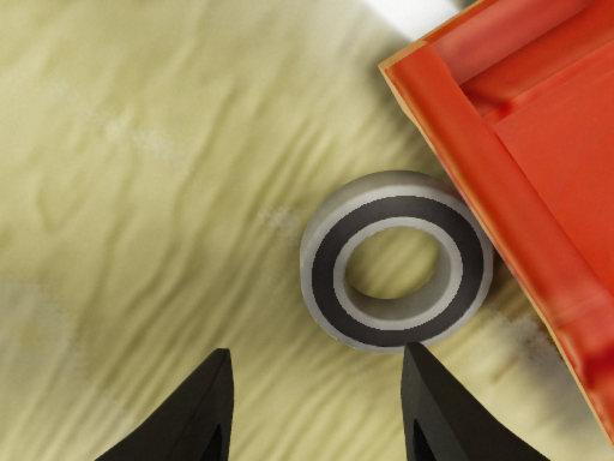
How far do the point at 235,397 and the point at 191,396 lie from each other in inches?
3.99

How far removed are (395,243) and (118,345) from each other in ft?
0.311

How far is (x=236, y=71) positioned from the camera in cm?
13.8

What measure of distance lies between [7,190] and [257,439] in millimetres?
117

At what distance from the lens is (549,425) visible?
0.193 metres

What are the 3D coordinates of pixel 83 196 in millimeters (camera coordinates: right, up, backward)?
(-63, 10, -151)

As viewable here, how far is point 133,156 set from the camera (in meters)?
0.147

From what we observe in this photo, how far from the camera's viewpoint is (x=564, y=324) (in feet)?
0.273

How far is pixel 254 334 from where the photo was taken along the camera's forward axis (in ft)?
0.567

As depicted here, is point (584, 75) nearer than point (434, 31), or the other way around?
point (434, 31)

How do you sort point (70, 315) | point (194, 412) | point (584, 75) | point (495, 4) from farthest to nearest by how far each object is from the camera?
1. point (70, 315)
2. point (584, 75)
3. point (495, 4)
4. point (194, 412)

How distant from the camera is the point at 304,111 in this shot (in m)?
0.143

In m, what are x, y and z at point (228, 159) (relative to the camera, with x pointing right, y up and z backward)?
(-0.022, 0.020, -0.148)

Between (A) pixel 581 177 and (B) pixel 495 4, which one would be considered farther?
(A) pixel 581 177

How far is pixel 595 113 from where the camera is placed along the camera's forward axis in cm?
14.3

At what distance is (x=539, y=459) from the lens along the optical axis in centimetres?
6.5

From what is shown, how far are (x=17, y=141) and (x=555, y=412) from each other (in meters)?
0.195
